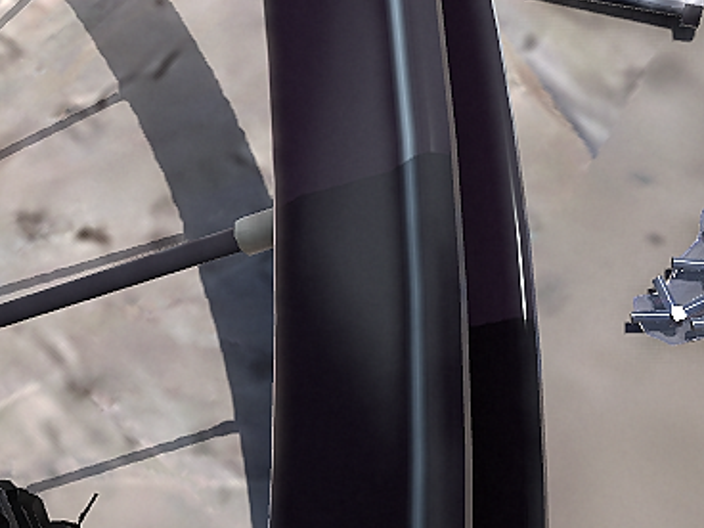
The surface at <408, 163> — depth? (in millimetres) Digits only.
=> 63
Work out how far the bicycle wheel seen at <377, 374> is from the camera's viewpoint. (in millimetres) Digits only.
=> 61
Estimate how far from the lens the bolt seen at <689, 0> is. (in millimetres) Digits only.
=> 249
